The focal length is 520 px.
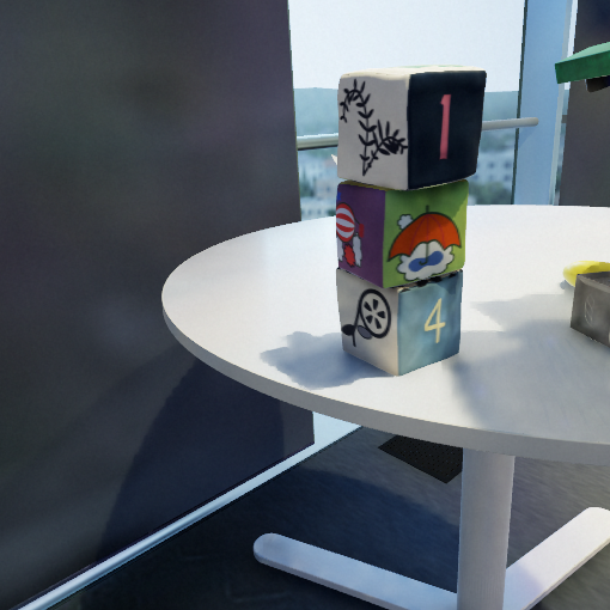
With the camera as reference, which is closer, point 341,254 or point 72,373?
point 341,254

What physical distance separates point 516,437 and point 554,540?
3.426ft

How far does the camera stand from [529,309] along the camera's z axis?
0.570m

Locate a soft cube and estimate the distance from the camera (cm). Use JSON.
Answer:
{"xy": [410, 313], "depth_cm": 41.7}

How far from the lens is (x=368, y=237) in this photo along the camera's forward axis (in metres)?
0.400

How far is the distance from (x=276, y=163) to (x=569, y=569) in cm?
111.4

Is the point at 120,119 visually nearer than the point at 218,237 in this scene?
Yes

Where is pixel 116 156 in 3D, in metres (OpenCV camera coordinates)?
(-0.372, -0.294, 1.012)

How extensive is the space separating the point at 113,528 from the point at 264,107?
104.2cm

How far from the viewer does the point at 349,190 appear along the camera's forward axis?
1.373 feet

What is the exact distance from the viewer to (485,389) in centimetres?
40.7

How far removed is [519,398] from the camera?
39.1cm

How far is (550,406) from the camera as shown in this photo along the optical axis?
1.246ft

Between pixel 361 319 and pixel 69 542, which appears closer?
pixel 361 319

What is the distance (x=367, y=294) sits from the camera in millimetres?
432

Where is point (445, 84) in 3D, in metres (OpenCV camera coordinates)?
(0.093, -0.147, 0.351)

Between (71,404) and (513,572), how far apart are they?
988 millimetres

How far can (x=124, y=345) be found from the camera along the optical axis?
110.8 cm
